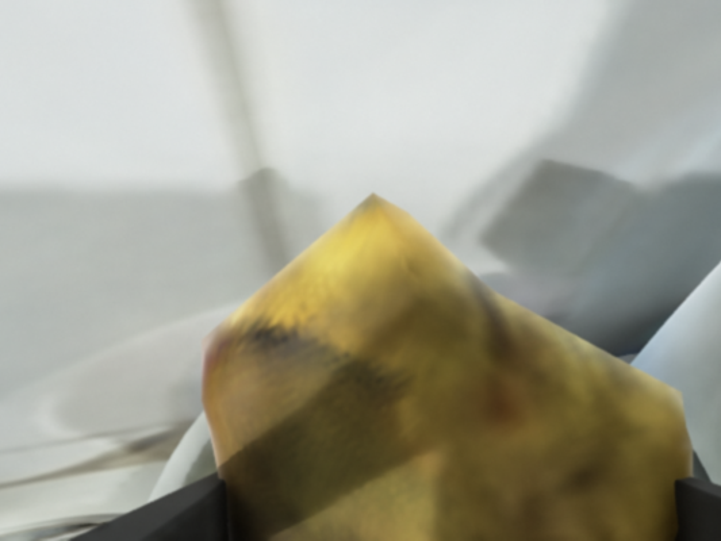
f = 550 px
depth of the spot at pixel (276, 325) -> 6.5 cm
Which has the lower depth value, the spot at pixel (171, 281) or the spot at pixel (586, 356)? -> The spot at pixel (586, 356)
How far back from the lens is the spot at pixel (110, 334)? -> 14.3 cm
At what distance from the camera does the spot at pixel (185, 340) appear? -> 15.1 cm
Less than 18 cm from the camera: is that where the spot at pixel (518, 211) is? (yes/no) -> Yes
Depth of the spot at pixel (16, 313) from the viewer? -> 12.7 cm
